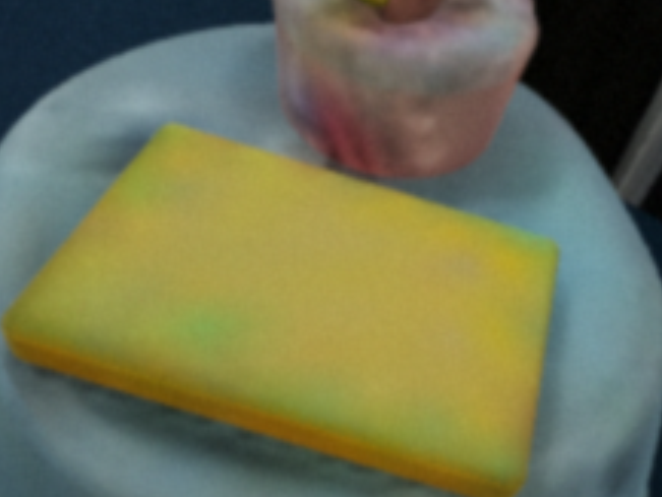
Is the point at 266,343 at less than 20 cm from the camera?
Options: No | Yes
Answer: Yes
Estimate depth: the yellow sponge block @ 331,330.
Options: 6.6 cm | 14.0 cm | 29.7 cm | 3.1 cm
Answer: 14.0 cm
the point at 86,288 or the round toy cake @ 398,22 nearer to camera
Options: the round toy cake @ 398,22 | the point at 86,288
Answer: the point at 86,288
